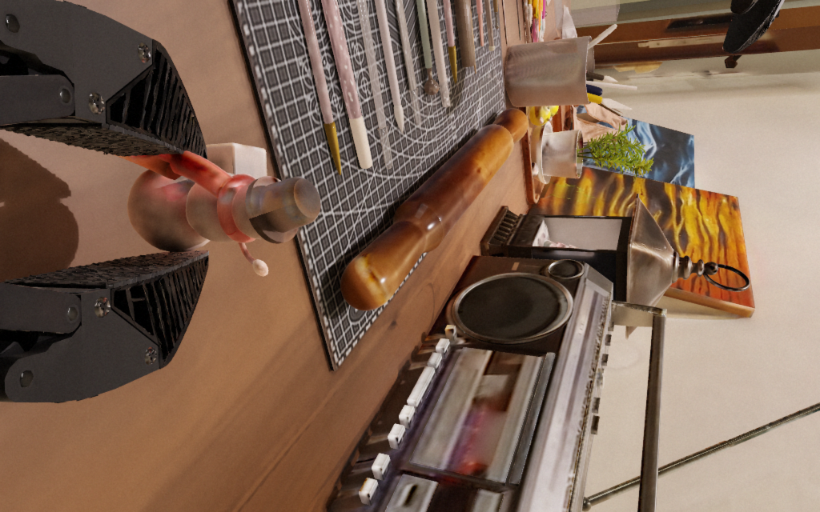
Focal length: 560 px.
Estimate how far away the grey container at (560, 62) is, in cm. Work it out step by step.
Actual size ≈ 7.7 cm
Edges: (548, 40), (551, 105)
Apparent size = √((551 − 548)² + (105 − 40)²) = 65 px
Depth = focal length × actual size / apparent size = 560 × 7.7 / 65 = 66.3 cm
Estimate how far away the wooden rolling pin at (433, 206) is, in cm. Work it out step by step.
Actual size ≈ 4.1 cm
Edges: (416, 190), (454, 225)
Apparent size = √((454 − 416)² + (225 − 190)²) = 52 px
Depth = focal length × actual size / apparent size = 560 × 4.1 / 52 = 44.2 cm
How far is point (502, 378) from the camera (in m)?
0.441
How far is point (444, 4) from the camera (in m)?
0.492
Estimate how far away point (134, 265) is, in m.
0.156
